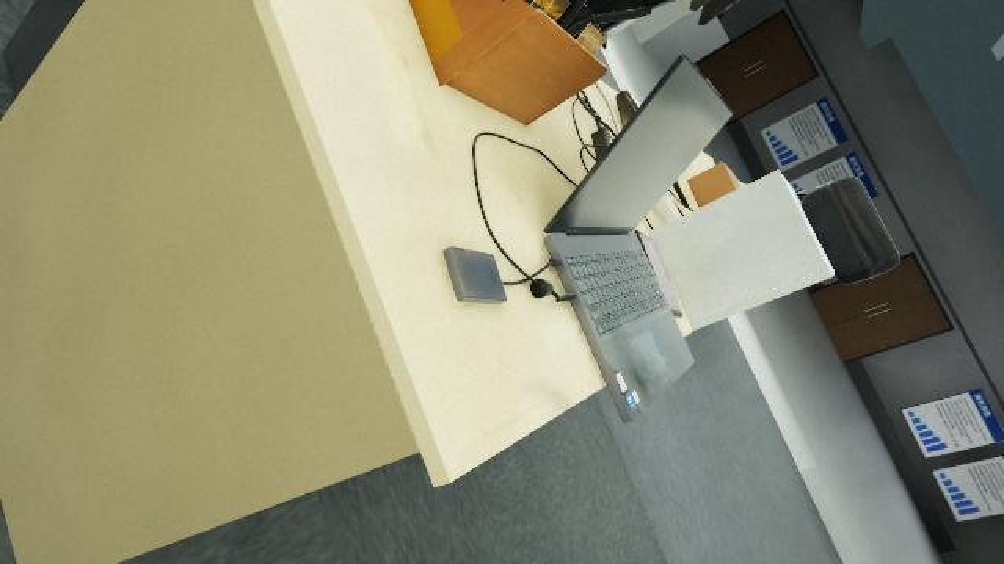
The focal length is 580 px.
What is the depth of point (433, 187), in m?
0.553
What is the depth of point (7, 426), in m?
0.757
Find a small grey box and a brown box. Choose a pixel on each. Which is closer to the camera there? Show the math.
Small grey box: pixel (482, 289), depth ≈ 52.5 cm
Brown box: pixel (485, 54), depth ≈ 63.6 cm
Comparison: 52.5 < 63.6
Closer to the camera: small grey box
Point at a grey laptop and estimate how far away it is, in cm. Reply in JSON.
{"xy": [629, 336], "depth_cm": 76.7}
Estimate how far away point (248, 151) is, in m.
0.491
